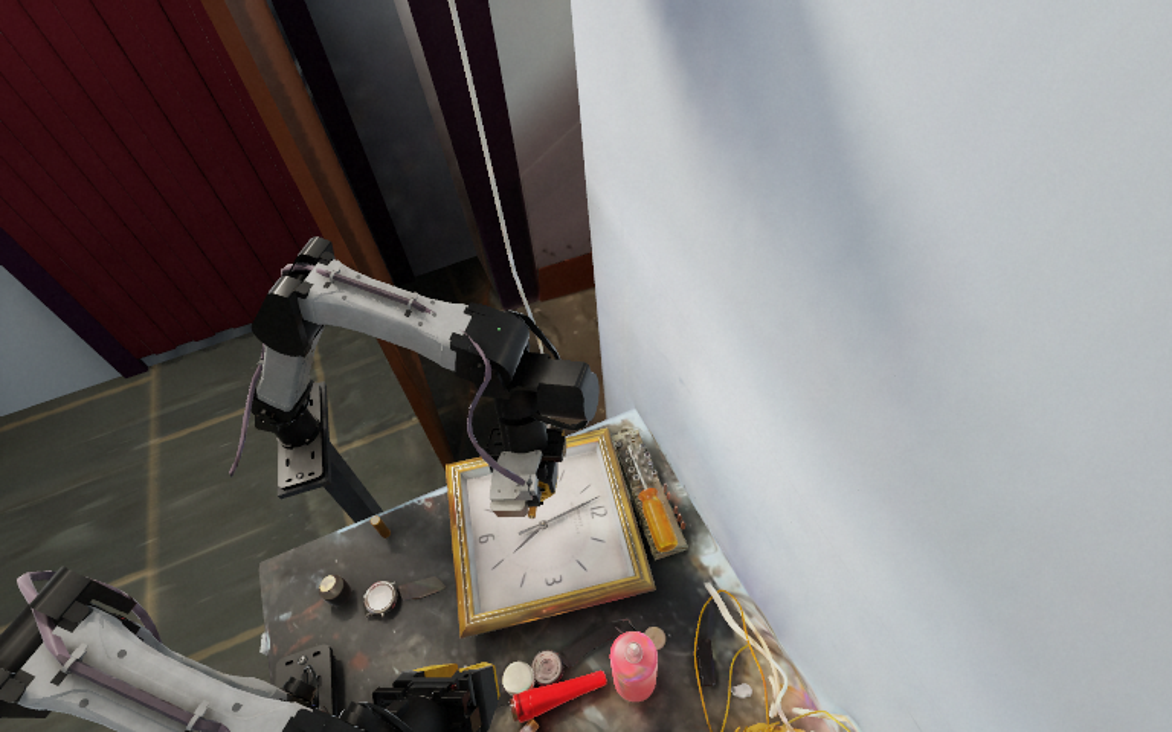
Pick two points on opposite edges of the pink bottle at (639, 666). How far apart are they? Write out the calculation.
Physical size ≈ 5.0 cm
Edge pixels: (612, 666), (657, 666)
Size in pixels = 657 - 612 = 45 px
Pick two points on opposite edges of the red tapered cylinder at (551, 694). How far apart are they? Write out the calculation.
Physical size ≈ 12.1 cm
Edge pixels: (511, 711), (604, 674)
Size in pixels = √((604 - 511)² + (711 - 674)²) = 100 px
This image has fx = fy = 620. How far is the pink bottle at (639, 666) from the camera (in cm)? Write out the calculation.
Depth = focal length · physical size / size in pixels = 620 · 5.0 / 45 = 68.9 cm
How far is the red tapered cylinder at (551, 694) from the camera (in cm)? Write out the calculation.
Depth = focal length · physical size / size in pixels = 620 · 12.1 / 100 = 75.0 cm
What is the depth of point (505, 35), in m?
1.601
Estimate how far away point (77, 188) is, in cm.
172.9
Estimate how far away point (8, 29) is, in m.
1.440
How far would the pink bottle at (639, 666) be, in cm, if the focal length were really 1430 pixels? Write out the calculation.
Depth = focal length · physical size / size in pixels = 1430 · 5.0 / 45 = 158.9 cm
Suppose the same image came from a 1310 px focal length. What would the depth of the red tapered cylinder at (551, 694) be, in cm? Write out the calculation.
Depth = focal length · physical size / size in pixels = 1310 · 12.1 / 100 = 158.5 cm
